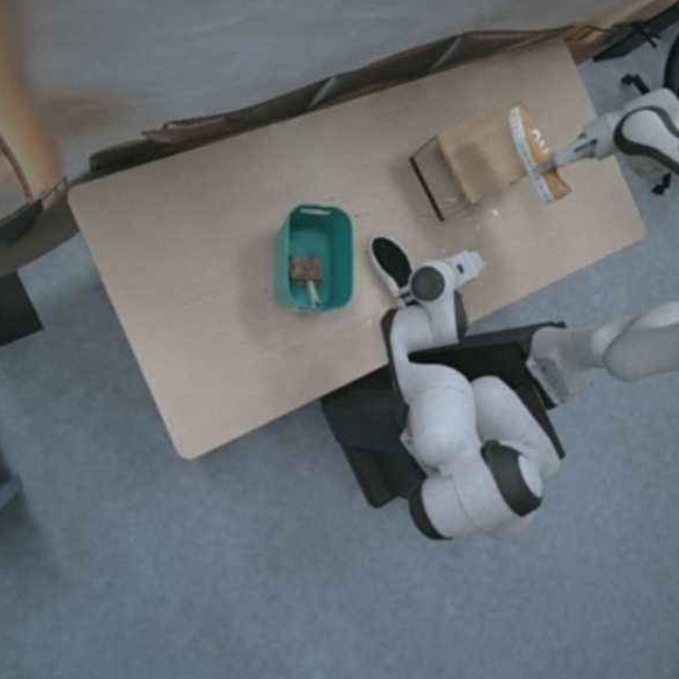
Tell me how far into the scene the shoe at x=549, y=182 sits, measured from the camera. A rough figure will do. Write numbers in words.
One hundred thirty-eight centimetres.

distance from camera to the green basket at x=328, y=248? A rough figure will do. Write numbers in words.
One hundred fifty-two centimetres.

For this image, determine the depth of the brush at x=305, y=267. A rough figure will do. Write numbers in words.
One hundred forty-five centimetres.

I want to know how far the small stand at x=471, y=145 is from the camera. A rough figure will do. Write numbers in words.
One hundred fifty-two centimetres.

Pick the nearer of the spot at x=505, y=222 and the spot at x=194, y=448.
The spot at x=194, y=448.

